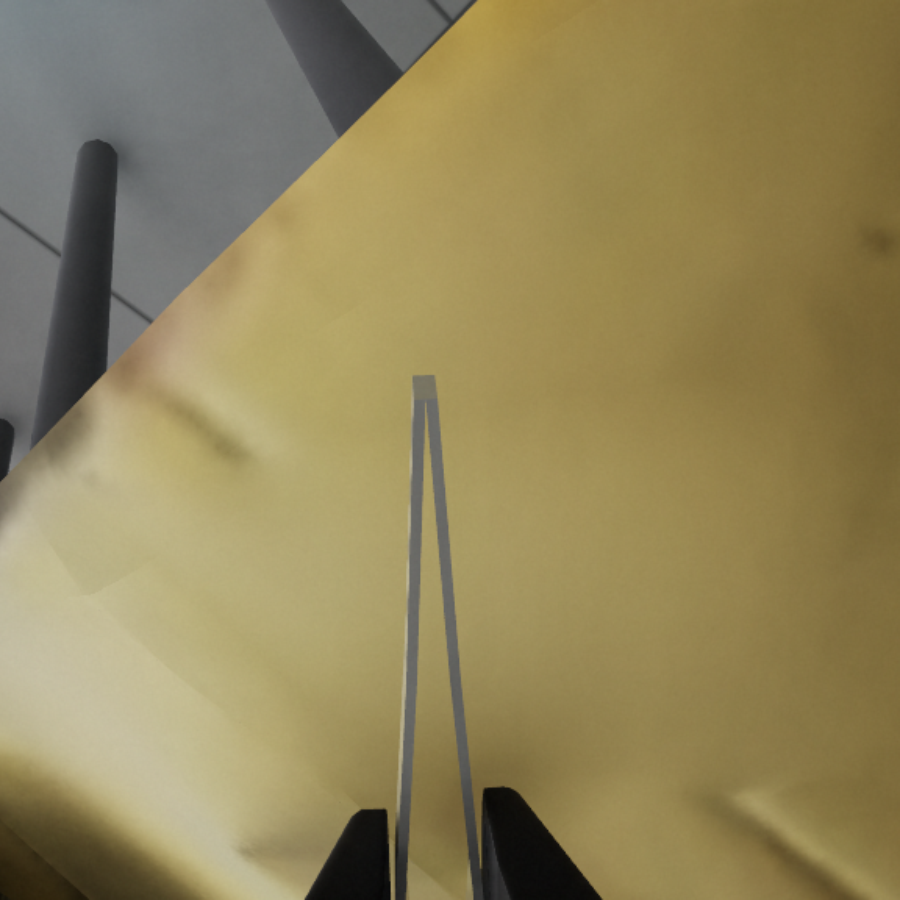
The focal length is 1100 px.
Sideways distance, fingertips to the spot at pixel (210, 789)?
Options: right 4 cm | left 4 cm
-> left 4 cm
Estimate the straight-line distance from the gripper tips to the spot at pixel (319, 791).
Options: 2 cm | 3 cm | 4 cm | 7 cm
-> 7 cm
How far must the jaws travel forward to reach the level of the spot at pixel (210, 789)?
Options: 7 cm | 12 cm
-> 7 cm
